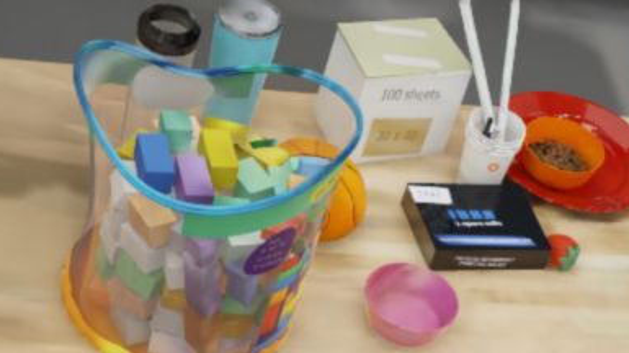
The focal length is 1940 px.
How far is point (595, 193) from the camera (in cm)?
273.8
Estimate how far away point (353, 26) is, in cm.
260.9
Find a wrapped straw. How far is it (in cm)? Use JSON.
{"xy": [512, 17], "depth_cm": 260.7}
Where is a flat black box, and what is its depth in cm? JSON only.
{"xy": [455, 223], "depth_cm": 255.7}
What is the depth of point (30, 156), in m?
2.491
